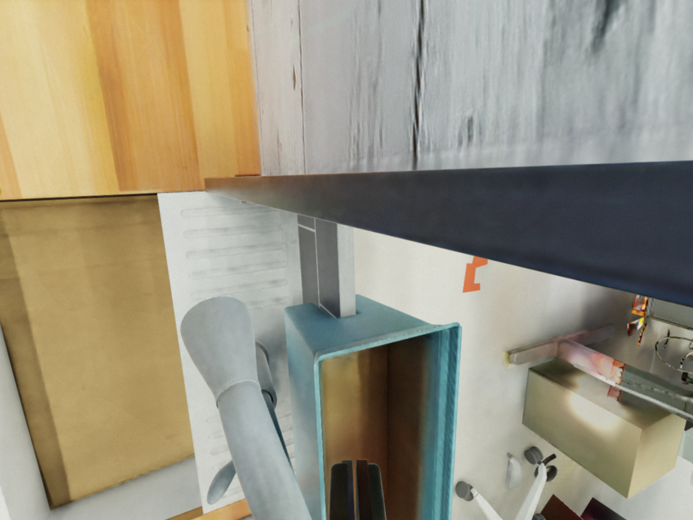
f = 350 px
Work out how far the white chair near (529, 511) is from the camera's viewpoint. Somewhere near 1.473 m.
Please estimate how far the tap lever near (218, 484) lies from the toy faucet near (279, 494). They're about 0.164 m apart.
The surface at (575, 376): how much farther than the surface at (245, 282)? by 1.082 m
Tell me which of the tap lever near (218, 484) and the toy faucet near (279, 494) is more distant from the lens. The tap lever, by depth.
Along the viewing direction, how far away is the surface at (448, 317)? The camera is 1.229 m from the surface at (448, 317).
how much further is the surface at (491, 495) than the surface at (124, 424) from the cam 1.158 m.
Distance of the surface at (183, 311) from the lens? It's 0.311 m away.
